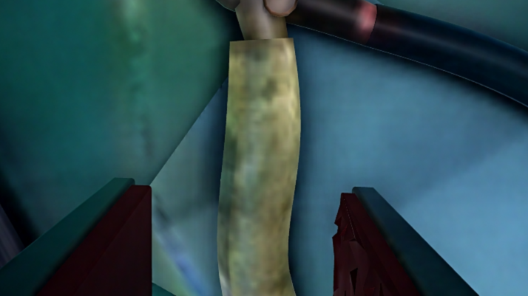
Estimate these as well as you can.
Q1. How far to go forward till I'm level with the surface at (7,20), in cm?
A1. 2.7 centimetres

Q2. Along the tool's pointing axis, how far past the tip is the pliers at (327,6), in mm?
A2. 16 millimetres

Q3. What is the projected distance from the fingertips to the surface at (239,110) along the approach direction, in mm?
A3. 12 millimetres

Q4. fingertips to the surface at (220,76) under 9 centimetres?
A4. Yes

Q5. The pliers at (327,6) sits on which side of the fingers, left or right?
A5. Right

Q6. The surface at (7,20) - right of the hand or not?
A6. No

